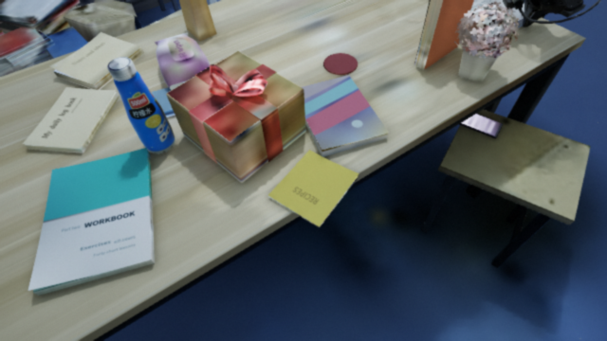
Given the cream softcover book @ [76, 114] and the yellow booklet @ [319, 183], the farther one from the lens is the cream softcover book.
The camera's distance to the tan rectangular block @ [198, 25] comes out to 100 centimeters.
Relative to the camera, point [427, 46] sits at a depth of 87 centimeters.
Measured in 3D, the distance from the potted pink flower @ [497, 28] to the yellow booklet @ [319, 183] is 50 centimeters.
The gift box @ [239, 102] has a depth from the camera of 68 centimeters.
